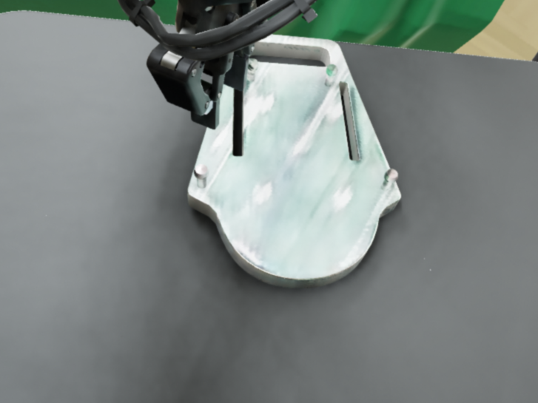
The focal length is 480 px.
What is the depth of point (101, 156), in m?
0.426
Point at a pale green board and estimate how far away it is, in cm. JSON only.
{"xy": [308, 177], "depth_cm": 43.2}
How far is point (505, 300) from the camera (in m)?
0.424
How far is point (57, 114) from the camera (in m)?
0.442
